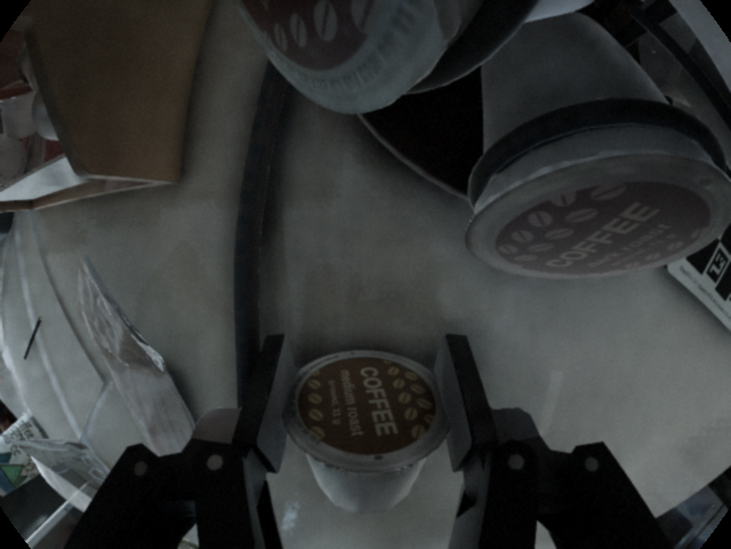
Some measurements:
A string stretched from the spot at pixel x=231, y=190 to the white pod at pixel x=356, y=453 would measure 3.9in.
The white pod at pixel x=356, y=453 appears at a camera distance of 2.5in.
The depth of the spot at pixel x=231, y=190 is 4.1in.
